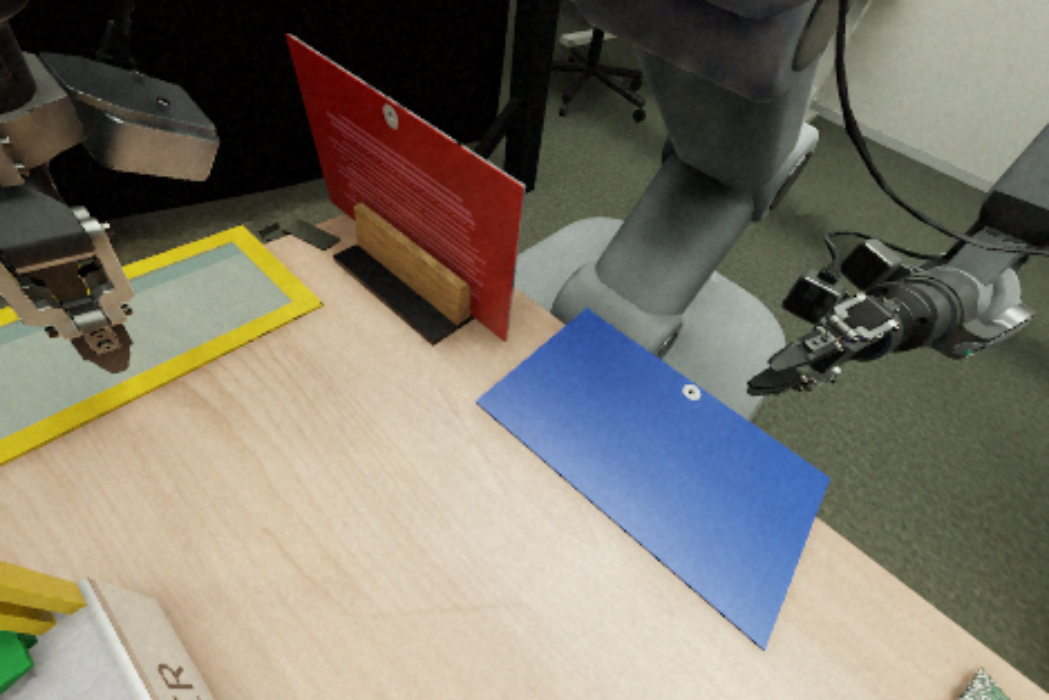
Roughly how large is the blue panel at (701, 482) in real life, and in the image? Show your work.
True size ≈ 23.7 cm
Opposite edges: (541, 345), (797, 565)
Size in pixels = sqrt((797 - 541)^2 + (565 - 345)^2) = 338 px
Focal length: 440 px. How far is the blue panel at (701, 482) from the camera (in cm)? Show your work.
Depth = focal length * true size / size in pixels = 440 * 23.7 / 338 = 30.9 cm
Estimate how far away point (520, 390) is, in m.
0.333
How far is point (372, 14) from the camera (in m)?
1.014
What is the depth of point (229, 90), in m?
0.948
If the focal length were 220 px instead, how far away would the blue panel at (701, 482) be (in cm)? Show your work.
Depth = focal length * true size / size in pixels = 220 * 23.7 / 338 = 15.4 cm
